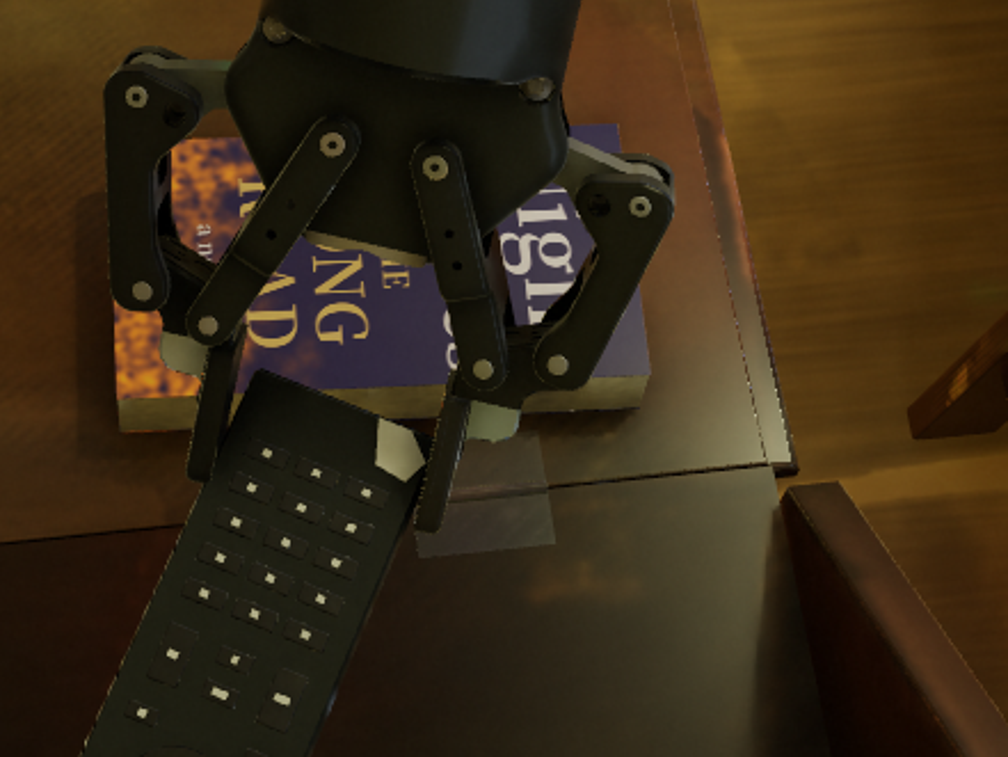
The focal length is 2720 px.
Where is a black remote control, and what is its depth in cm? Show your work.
Location: (300, 479)
Edge pixels: (169, 558), (358, 640)
Apparent size = √((358 - 169)² + (640 - 558)²) = 206 px
True size ≈ 5.1 cm
Depth = focal length · true size / apparent size = 2720 · 5.1 / 206 = 67.3 cm
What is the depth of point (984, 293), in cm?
195.6
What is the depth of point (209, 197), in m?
1.006
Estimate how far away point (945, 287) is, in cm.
195.6
